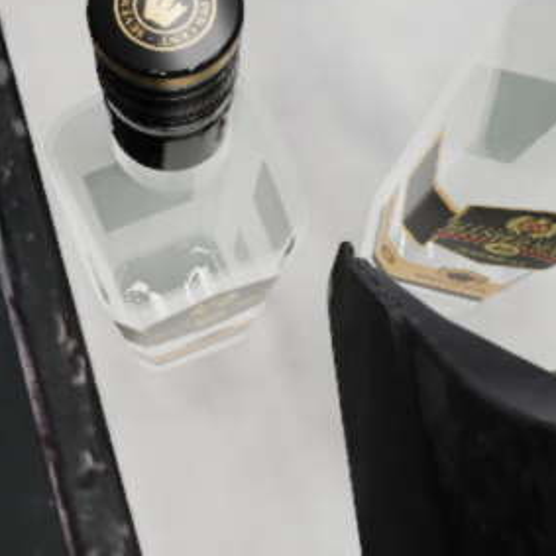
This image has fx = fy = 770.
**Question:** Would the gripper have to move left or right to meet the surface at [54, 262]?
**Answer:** left

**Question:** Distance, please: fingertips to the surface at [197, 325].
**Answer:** 6 inches

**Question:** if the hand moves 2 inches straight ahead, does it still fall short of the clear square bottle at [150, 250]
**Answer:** no

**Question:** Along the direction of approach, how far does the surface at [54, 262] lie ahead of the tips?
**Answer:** 6 inches

